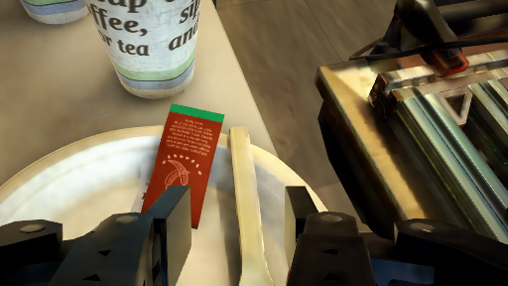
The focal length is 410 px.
**After a 5 cm push forward along its pointing axis, is the end effector still shy of the spoon at x=245, y=193?**
yes

**Looking at this frame, how far are the fingertips from point x=218, y=213? Tell me briefly.**
Distance is 12.5 cm.

**Need to align with point x=13, y=216: what's my horizontal and vertical correction? Tell me briefly.**
Roughly 13.4 cm left and 3.1 cm down.

**Is the gripper going to be short of point x=13, y=216 even after moving 4.5 cm in the direction it points?**
yes

